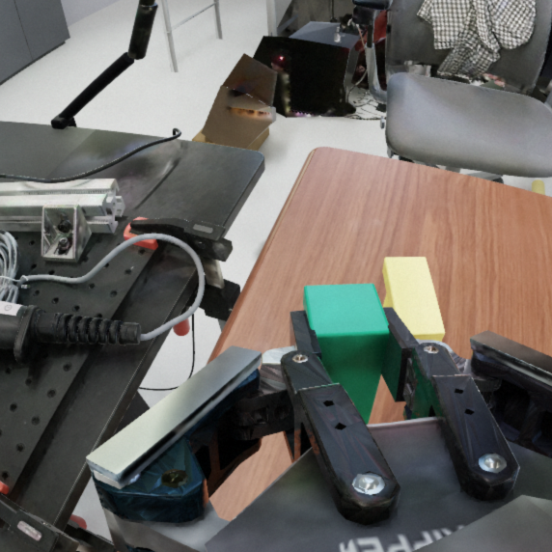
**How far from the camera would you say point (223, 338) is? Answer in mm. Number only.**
297

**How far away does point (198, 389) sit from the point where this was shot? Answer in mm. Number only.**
103

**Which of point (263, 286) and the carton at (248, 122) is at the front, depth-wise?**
point (263, 286)

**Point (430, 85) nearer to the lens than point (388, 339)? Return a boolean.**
false

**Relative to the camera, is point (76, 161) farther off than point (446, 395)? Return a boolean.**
true

